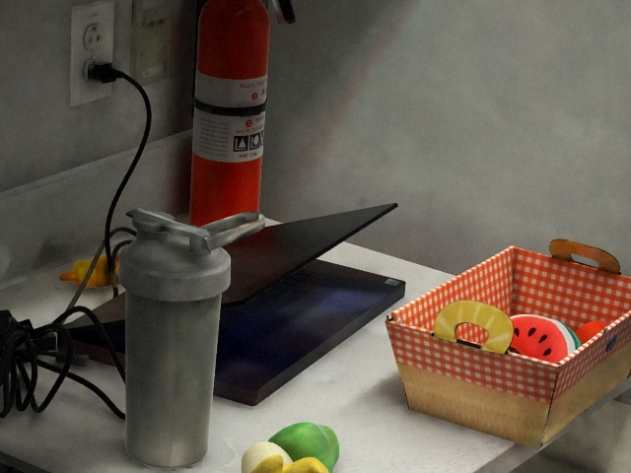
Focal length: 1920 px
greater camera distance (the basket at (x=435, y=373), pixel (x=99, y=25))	Pixel (x=99, y=25).
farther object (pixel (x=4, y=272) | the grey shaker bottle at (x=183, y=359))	Pixel (x=4, y=272).
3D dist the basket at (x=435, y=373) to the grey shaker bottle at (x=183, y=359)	28 centimeters.
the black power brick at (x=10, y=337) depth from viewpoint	181 centimeters.
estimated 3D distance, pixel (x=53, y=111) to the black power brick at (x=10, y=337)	39 centimeters.
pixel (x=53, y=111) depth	213 centimeters.
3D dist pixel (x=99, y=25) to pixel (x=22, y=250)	27 centimeters.
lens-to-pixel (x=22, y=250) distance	212 centimeters.
